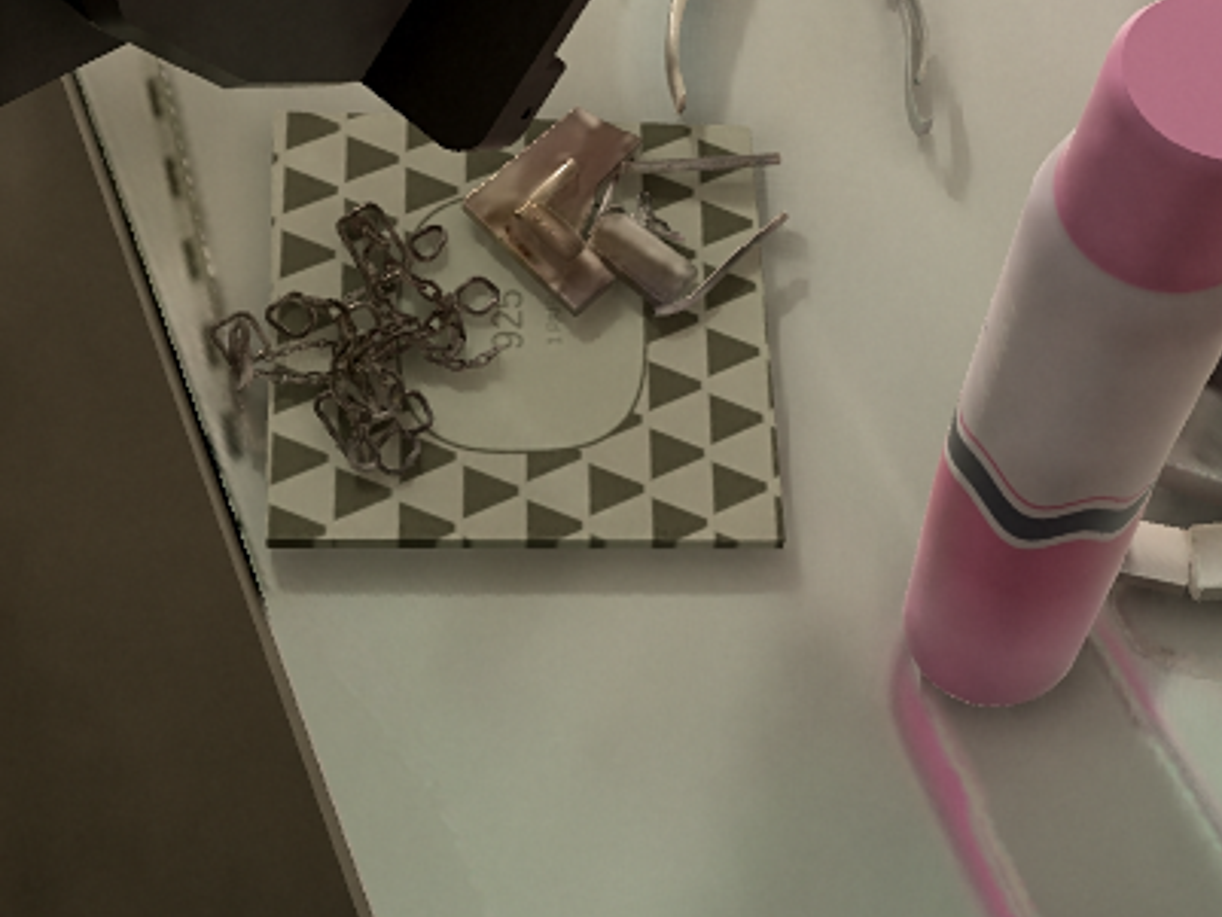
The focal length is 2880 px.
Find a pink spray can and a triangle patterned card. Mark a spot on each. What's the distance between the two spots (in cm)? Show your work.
Pink spray can: pixel (1126, 193), depth: about 39.7 cm
Triangle patterned card: pixel (699, 473), depth: about 53.9 cm
Offset in the image plane: about 8.8 cm
Depth offset = 53.9 - 39.7 = 14.2 cm
Distance = sqrt(offset in the image plane^2 + depth offset^2) = sqrt(8.8^2 + 14.2^2) = 16.7 cm
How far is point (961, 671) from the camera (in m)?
0.52
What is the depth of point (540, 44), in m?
0.44
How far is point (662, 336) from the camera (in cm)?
55.3
